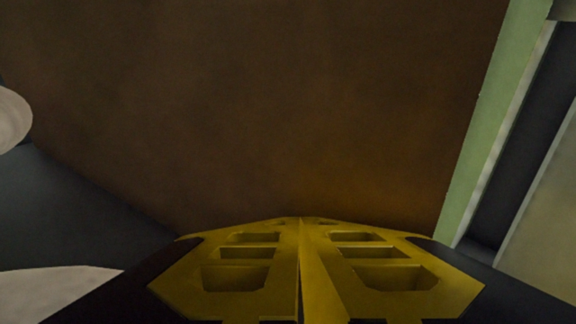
forward gap from the jaw tips along the gripper's axis to point (129, 131) (millimeters):
48
point (106, 229) camera range (millimeters):
150
lateral and vertical TCP move to point (129, 131) (millimeters; use signs: + is right and up):
(-73, +20)
jaws-to-point (527, 277) translation (millimeters; count right and up and forward as positive):
(+84, -24, +8)
point (106, 229) left/right of gripper:
left
